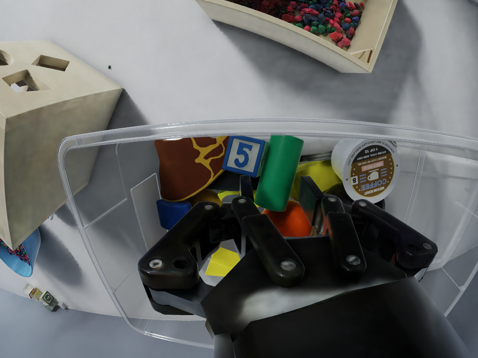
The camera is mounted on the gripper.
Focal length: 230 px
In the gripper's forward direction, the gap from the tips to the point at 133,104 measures 3 inches.
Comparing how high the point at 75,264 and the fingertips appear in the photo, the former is lower.
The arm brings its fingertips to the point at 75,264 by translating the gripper 13 inches left, 8 inches down and 4 inches forward.
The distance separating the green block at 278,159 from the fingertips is 1 inch.
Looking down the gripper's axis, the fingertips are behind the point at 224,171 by 2 inches.
